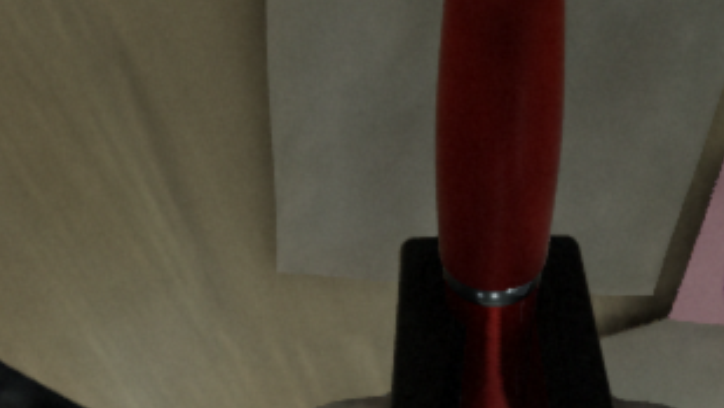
Along the camera's viewing axis, the red pen at pixel x=518, y=78 is 8 centimeters out.
A string stretched from the spot at pixel x=10, y=66 to the red pen at pixel x=518, y=78 would measure 17 centimeters.
Seen from the camera, of the spot at pixel x=235, y=167 and the spot at pixel x=434, y=306 the further one is the spot at pixel x=235, y=167.
By my estimate, the spot at pixel x=118, y=219 is 24 centimeters from the camera.
Between the spot at pixel x=223, y=301 and the spot at pixel x=680, y=92, the object deeper in the scene is the spot at pixel x=223, y=301.
The distance from the camera to the spot at pixel x=148, y=85 comes out to 21 centimeters.
